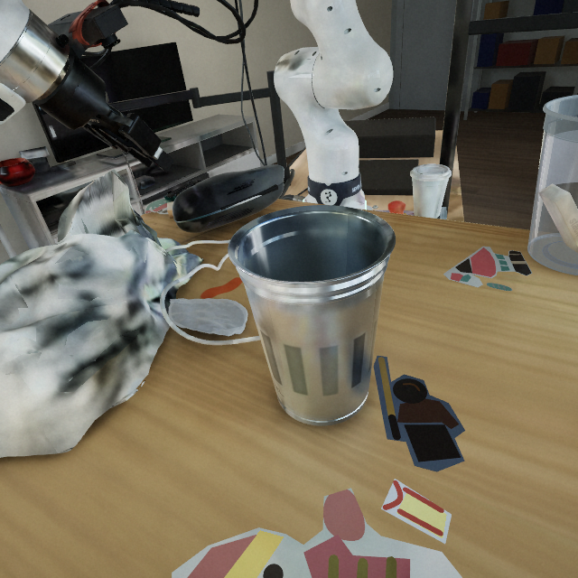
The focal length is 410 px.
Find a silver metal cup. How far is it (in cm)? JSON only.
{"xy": [307, 334], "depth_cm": 21.4}
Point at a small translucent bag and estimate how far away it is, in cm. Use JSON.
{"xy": [188, 312], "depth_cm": 36.9}
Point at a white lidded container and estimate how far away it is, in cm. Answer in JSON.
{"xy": [427, 196], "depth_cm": 95.7}
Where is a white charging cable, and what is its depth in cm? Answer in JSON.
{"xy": [234, 341], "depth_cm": 32.3}
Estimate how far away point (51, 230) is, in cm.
220.5
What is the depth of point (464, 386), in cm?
28.4
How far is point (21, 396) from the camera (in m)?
0.264
